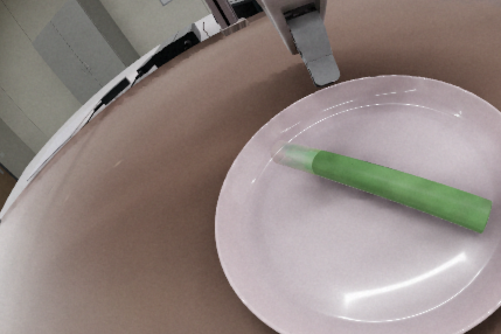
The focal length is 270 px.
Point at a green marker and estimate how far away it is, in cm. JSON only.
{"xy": [473, 216], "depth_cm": 10.3}
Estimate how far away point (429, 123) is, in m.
0.160
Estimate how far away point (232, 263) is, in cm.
14.0
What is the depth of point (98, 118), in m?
0.636
